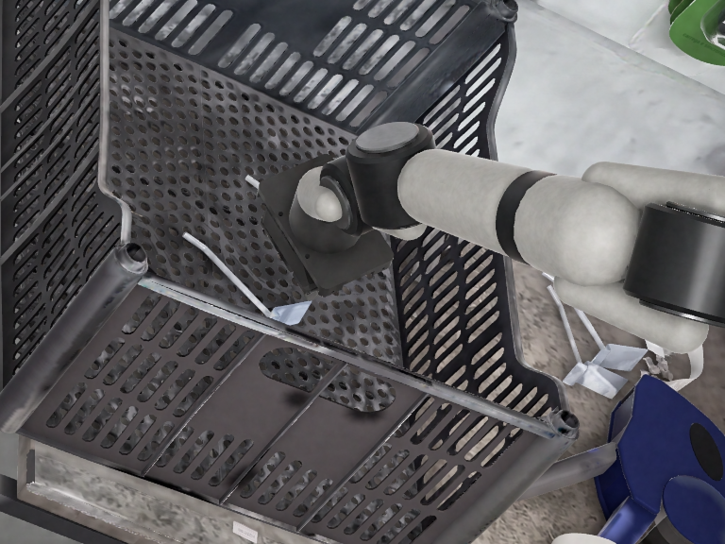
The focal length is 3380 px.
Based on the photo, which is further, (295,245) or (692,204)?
(295,245)

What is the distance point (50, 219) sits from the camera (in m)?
2.487

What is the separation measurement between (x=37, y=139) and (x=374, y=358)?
34.2 cm

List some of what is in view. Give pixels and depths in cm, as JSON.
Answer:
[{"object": "black plastic crate", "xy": [267, 419], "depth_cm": 244.6}, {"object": "metal hook", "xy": [278, 314], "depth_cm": 263.2}]

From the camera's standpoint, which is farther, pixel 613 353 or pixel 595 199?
pixel 613 353

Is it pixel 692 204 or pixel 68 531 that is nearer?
pixel 692 204

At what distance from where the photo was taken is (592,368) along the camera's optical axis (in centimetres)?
286.5

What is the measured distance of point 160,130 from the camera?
8.977 ft

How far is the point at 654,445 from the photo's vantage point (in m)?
2.793

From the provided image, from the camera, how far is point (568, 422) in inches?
98.02

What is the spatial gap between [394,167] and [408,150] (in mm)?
16

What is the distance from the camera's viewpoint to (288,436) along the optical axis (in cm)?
246.1

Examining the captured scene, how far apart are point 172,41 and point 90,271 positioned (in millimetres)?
472

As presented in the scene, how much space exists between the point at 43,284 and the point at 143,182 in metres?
0.263

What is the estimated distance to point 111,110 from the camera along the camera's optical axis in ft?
8.902

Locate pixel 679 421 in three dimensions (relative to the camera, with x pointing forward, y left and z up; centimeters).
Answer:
(282.9, -26.5, -12.5)

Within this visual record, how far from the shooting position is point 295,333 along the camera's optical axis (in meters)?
2.371

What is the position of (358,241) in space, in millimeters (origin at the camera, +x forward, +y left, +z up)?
(2555, 3, 23)
